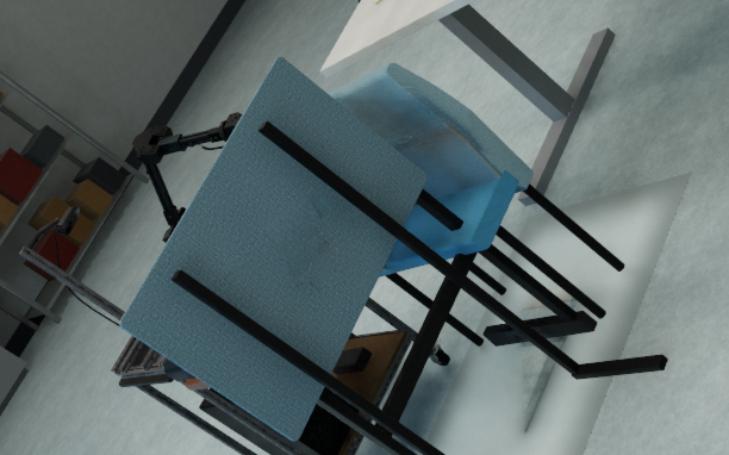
Query: Estimate the distance that separates the point at (324, 292) and the point at (326, 154).
1. 29 centimetres
2. 17 centimetres
3. 10 centimetres
4. 6 centimetres
Result: 1
Query: Which is the more distant of the point at (458, 169) and the point at (232, 240)?
1. the point at (458, 169)
2. the point at (232, 240)
Result: 1
Query: Estimate, in the real 3D scene, the distance from the point at (593, 145) to the point at (232, 240).
1. 605 centimetres
2. 291 centimetres
3. 140 centimetres
4. 67 centimetres
Result: 3
Query: Estimate the camera's range to the point at (324, 292).
1. 403 centimetres
2. 262 centimetres
Result: 2
Query: Would the point at (326, 154) be more than 190 centimetres from the camera in this shot?
1. No
2. Yes
Result: 2
Query: What's the range from the camera to the point at (658, 393)?
1. 268 centimetres
2. 152 centimetres
Result: 1
Query: How far away from the viewer does the point at (593, 145) sit?
1. 513 centimetres
2. 739 centimetres
3. 357 centimetres
4. 248 centimetres
Result: 3
